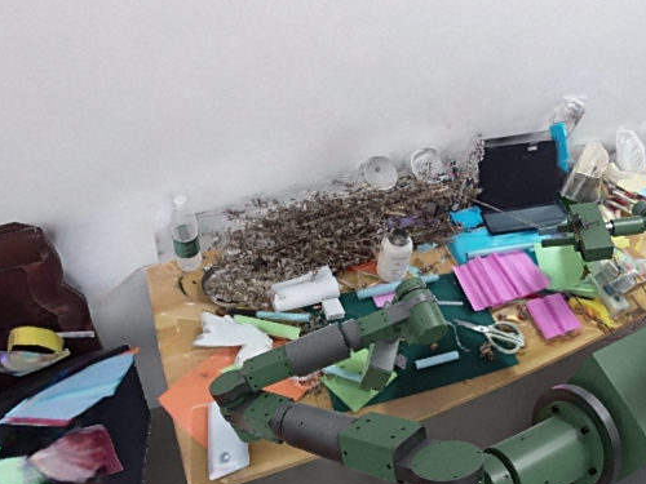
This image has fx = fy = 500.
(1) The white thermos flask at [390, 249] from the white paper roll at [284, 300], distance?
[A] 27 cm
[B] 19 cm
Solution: A
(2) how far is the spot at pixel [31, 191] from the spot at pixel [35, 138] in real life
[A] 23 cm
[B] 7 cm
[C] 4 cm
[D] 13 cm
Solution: D
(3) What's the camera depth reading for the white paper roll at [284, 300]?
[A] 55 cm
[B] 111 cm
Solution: B
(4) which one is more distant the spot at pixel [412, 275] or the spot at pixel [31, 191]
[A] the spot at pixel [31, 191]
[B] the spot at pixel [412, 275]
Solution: B
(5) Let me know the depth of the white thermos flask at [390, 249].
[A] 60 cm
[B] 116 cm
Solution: B
